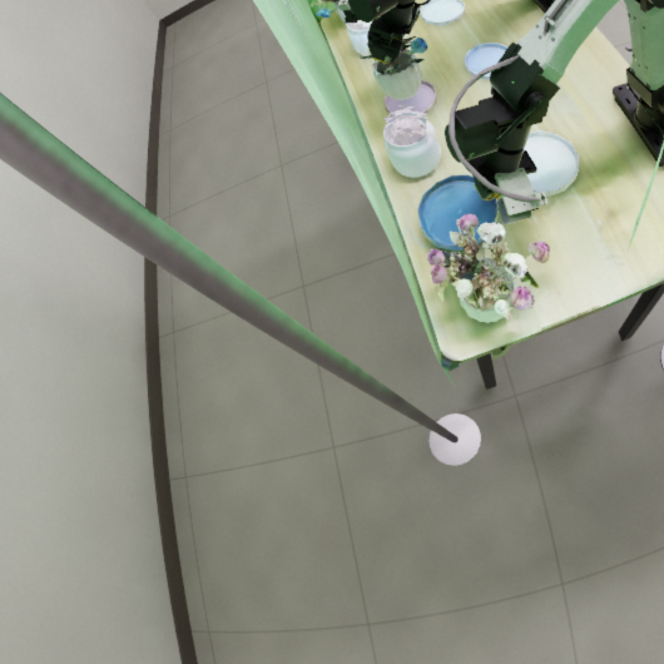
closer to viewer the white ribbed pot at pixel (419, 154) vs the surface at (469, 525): The white ribbed pot at pixel (419, 154).
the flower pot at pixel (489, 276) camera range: 0.72 meters.
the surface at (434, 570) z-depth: 1.35 meters.
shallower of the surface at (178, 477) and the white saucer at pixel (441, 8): The white saucer at pixel (441, 8).
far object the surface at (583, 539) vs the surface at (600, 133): The surface at (583, 539).
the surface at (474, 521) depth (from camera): 1.35 meters.
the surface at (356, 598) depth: 1.40 meters.
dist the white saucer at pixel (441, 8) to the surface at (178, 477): 1.78 meters.
